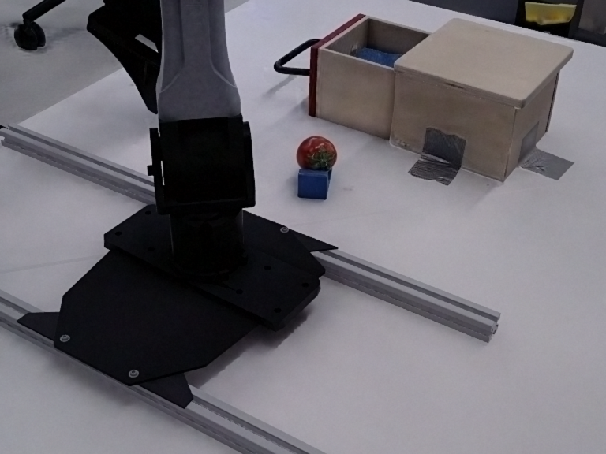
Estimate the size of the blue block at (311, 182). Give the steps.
Physical size ≈ 3.3 cm
Opposite edges: (298, 182), (329, 184)
Size in pixels = √((329 − 298)² + (184 − 182)²) = 31 px
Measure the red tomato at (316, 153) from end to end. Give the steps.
Physical size ≈ 4.1 cm
Opposite edges: (296, 152), (336, 154)
Size in pixels = √((336 − 296)² + (154 − 152)²) = 40 px
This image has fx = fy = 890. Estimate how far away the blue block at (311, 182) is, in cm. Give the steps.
Depth = focal length × physical size ÷ size in pixels = 890 × 3.3 ÷ 31 = 94.7 cm
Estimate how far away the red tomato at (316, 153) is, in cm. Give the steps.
Depth = focal length × physical size ÷ size in pixels = 890 × 4.1 ÷ 40 = 91.2 cm
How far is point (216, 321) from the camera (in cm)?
73.2
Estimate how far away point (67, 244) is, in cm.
85.1
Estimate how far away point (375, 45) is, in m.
1.091
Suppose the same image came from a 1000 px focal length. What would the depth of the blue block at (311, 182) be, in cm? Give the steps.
Depth = focal length × physical size ÷ size in pixels = 1000 × 3.3 ÷ 31 = 106.5 cm
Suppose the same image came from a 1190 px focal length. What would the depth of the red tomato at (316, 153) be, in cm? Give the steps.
Depth = focal length × physical size ÷ size in pixels = 1190 × 4.1 ÷ 40 = 122.0 cm
